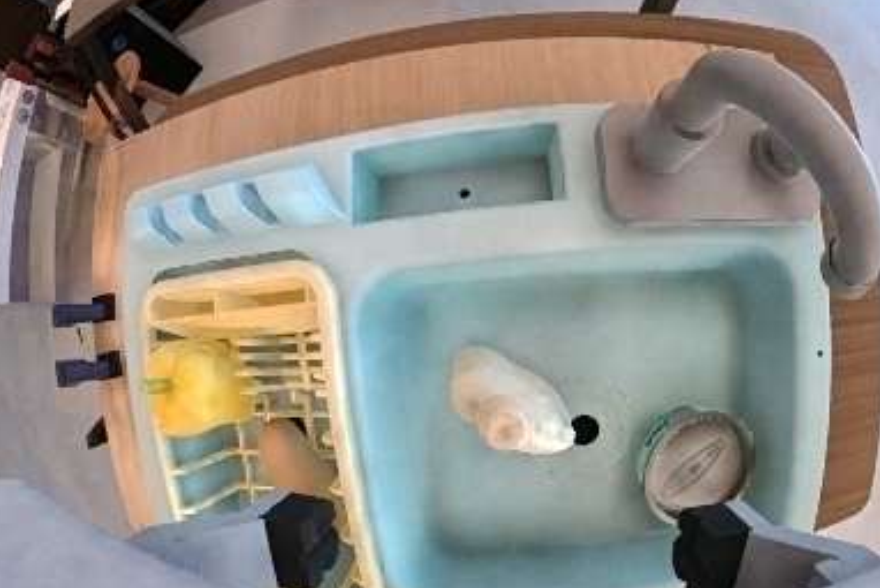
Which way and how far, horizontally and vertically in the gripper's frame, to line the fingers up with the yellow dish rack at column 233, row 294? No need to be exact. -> The sideways and vertical offset from the gripper's axis to the yellow dish rack at column 233, row 294 is 14 cm left and 6 cm up.
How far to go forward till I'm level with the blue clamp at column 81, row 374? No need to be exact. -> Still 14 cm.
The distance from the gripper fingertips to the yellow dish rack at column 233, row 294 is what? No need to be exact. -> Something like 18 cm.
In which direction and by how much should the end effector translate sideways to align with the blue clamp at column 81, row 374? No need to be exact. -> Should be 37 cm left.
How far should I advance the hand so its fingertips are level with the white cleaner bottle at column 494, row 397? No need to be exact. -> Around 6 cm forward.
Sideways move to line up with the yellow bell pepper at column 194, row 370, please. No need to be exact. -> Roughly 15 cm left for the yellow bell pepper at column 194, row 370.
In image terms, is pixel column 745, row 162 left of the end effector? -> No.
